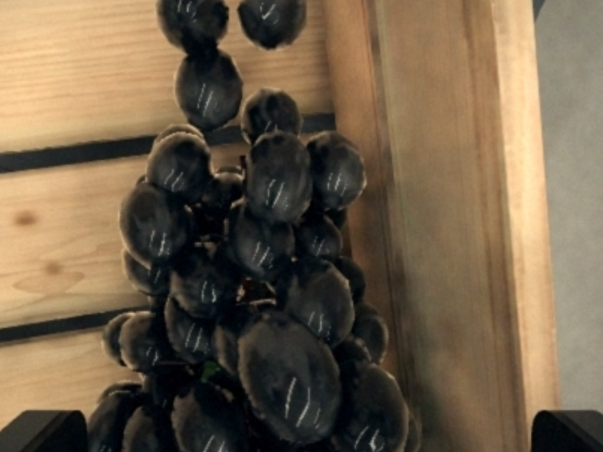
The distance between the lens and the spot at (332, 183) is 13.2 cm.
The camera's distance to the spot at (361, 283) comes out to 16.5 cm.
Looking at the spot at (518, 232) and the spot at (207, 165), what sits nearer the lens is the spot at (518, 232).
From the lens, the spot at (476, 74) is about 9.4 cm away.
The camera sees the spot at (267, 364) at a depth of 9.1 cm.
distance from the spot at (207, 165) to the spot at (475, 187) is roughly 7.4 cm
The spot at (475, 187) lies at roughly 10.1 cm from the camera.
